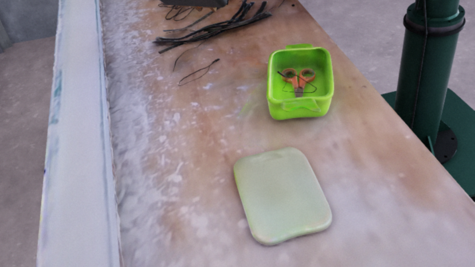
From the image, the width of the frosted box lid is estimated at 0.118m.
